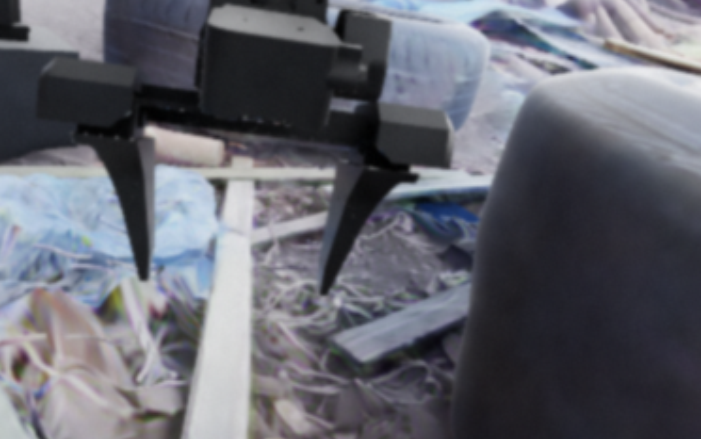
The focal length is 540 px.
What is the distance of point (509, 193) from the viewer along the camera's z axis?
270 mm

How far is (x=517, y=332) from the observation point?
9.13 inches

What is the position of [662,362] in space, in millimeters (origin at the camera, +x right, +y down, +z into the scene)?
(87, 40, 163)

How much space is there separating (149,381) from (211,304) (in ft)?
0.21

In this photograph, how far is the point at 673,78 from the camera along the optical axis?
37.2cm

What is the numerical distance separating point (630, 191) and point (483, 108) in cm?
88.8

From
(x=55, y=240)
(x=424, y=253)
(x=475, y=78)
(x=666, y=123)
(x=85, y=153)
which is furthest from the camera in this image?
(x=475, y=78)

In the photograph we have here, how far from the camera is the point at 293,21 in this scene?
210 mm

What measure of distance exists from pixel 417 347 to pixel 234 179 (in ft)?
0.94

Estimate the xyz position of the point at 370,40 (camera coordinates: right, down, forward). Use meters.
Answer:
(0.007, -0.065, 0.194)

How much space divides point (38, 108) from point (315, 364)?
0.22 meters

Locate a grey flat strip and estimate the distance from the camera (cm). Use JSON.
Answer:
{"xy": [441, 315], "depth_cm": 41.3}

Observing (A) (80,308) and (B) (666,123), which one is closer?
(B) (666,123)

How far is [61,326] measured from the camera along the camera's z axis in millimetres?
286

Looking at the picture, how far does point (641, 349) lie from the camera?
16.9cm

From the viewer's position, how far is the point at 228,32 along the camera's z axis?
0.566 ft

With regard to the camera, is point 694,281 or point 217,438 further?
point 217,438

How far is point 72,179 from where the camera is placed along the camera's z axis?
18.15 inches
